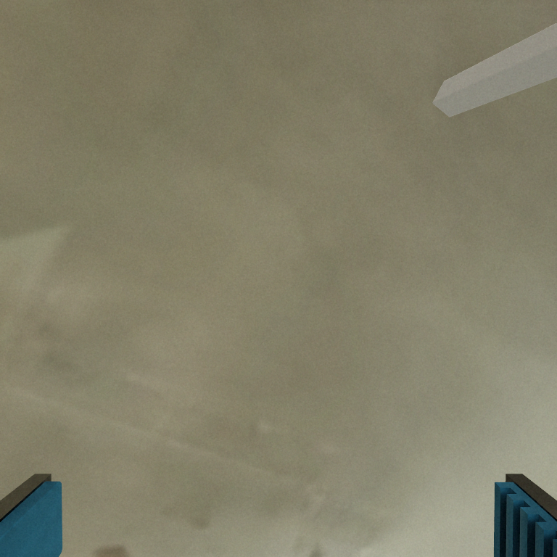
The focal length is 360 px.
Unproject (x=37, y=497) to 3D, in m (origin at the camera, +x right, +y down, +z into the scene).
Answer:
(-0.047, 0.043, 0.070)

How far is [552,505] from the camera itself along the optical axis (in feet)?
0.221

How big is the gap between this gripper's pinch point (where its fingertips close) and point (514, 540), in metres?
0.046

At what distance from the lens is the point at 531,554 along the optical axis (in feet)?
0.215

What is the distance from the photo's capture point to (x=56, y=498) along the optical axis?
7.5cm

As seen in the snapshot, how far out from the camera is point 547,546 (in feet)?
0.201

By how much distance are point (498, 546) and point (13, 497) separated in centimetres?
9.7

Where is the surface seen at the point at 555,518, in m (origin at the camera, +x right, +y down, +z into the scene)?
(0.049, 0.042, 0.064)

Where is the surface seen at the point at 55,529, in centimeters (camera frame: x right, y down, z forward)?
(-4.6, 5.2, 7.4)

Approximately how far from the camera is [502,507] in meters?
0.073

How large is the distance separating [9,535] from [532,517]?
0.302 ft

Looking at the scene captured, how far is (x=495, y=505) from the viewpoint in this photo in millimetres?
75

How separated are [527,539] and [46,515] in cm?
9.1

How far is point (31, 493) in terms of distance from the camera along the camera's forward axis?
0.234 feet

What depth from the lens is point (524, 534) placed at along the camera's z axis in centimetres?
6.6

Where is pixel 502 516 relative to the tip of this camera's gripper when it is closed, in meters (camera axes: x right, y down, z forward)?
(0.046, -0.002, -0.003)

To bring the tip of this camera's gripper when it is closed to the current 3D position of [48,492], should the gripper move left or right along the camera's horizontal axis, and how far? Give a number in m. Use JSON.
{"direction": "left", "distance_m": 0.046}

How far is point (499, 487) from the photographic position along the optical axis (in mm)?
74
